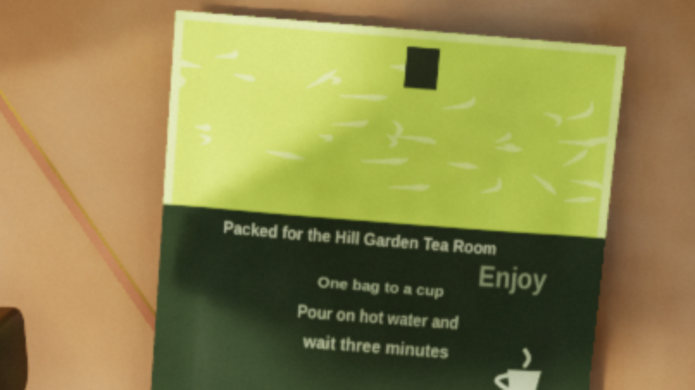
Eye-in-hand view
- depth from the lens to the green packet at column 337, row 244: 12.7 centimeters
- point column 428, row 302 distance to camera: 12.8 centimeters
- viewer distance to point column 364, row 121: 12.7 centimeters
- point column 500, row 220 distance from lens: 12.8 centimeters
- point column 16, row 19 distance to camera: 12.7 centimeters
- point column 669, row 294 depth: 13.6 centimeters
